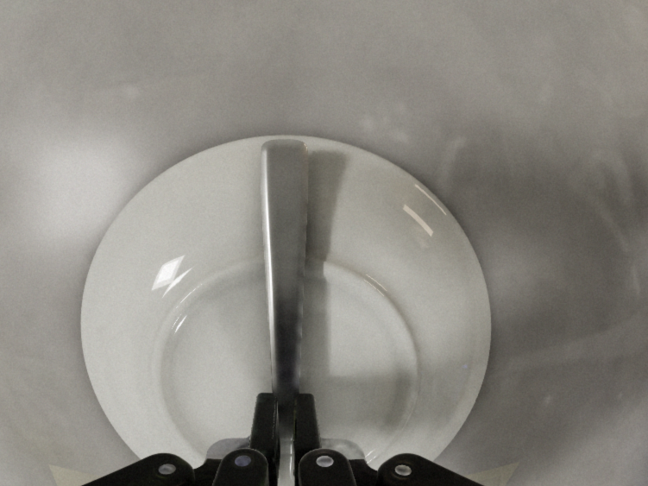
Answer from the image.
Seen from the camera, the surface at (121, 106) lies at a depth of 14 cm.
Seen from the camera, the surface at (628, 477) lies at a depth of 21 cm.
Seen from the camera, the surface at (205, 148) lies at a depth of 15 cm.
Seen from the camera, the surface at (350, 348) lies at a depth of 14 cm.
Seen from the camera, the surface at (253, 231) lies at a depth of 14 cm.
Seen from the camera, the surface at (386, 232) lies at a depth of 14 cm.
